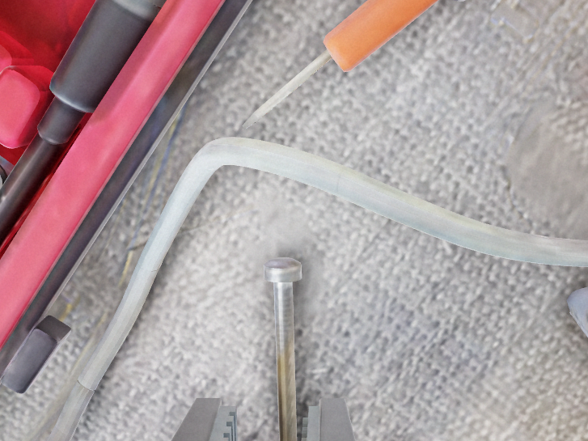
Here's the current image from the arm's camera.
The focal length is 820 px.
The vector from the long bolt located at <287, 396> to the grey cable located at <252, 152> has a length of 6.5 centimeters.
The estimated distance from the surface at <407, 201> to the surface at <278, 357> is 6.5 centimeters.
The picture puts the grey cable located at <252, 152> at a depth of 11.2 centimeters.
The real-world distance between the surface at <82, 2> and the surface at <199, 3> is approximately 2.8 centimeters.
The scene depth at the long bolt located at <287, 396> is 16.0 centimeters.
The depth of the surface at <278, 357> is 15.9 centimeters.
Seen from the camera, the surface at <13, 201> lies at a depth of 14.4 centimeters.
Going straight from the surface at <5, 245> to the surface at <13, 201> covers 1.7 centimeters.
